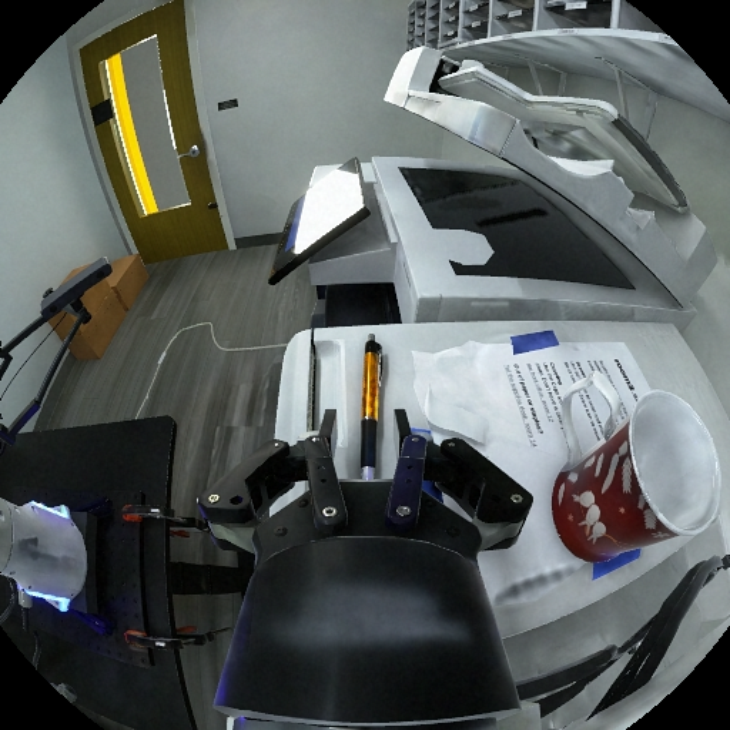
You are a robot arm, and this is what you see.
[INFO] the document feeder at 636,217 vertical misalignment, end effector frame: up by 0.189 metres
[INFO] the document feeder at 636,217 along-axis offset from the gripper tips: 0.083 metres
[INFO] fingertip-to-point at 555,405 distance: 0.169 metres
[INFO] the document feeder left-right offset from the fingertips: right by 0.308 metres
